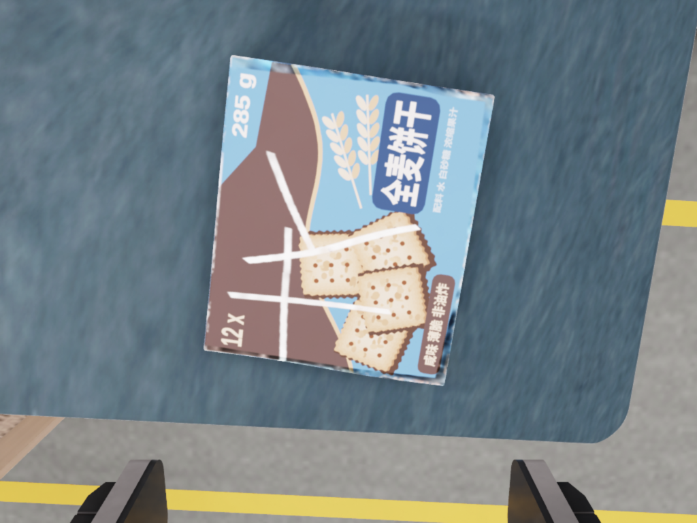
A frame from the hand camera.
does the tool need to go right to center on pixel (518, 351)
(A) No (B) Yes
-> B
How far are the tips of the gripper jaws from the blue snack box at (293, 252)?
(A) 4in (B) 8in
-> B
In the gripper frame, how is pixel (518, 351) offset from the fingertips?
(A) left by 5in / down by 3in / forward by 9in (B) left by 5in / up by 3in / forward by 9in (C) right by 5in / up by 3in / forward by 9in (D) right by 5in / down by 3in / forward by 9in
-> D
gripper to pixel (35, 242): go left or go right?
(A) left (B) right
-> A
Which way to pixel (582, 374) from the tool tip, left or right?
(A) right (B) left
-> A
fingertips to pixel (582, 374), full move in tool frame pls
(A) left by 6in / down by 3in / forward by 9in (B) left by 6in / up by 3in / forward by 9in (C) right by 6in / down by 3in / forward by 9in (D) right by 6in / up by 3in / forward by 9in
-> C
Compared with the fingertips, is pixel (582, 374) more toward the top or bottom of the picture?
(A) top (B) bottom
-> A
